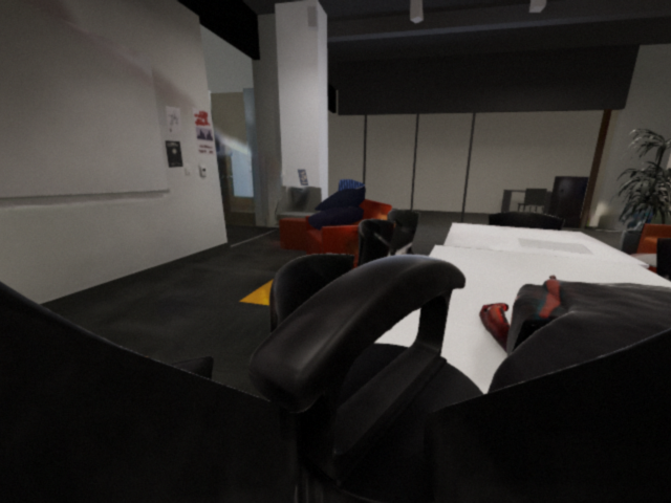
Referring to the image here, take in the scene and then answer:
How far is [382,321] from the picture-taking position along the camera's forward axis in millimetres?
68

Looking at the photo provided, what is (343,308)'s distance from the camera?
63 mm

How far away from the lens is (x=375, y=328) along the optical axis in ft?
0.215

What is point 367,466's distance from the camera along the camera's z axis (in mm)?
70

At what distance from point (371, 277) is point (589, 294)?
0.502 meters

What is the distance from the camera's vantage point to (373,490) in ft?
0.212

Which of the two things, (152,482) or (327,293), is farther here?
(327,293)

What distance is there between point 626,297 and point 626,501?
1.756 feet

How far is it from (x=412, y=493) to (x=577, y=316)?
36.3 cm

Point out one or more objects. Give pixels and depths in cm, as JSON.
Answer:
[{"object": "flat grey rectangle", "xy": [582, 249], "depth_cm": 121.1}]

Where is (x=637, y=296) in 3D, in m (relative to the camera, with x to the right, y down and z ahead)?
(0.441, 0.067, 0.378)

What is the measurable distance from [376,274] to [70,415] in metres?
0.063

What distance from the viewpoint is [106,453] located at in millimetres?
20

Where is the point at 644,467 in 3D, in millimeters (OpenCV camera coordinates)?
(20, 14, 16)

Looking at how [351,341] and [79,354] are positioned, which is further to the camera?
[351,341]

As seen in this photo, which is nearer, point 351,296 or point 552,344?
point 351,296

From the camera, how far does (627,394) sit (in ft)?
0.057

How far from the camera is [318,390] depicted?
52mm
